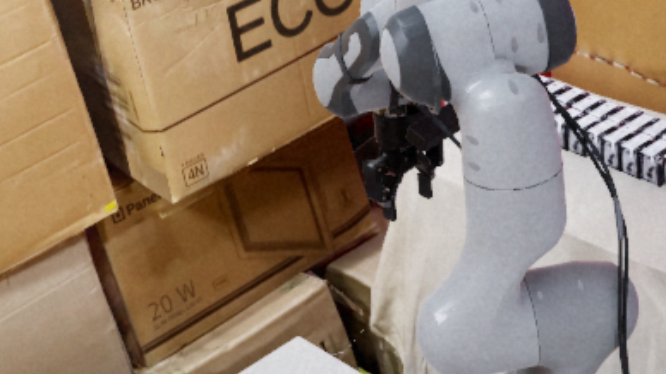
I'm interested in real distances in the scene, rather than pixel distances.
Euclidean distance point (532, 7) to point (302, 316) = 1.29m
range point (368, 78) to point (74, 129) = 0.70m
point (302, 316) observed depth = 3.12m
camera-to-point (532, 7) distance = 1.93m
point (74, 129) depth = 2.78m
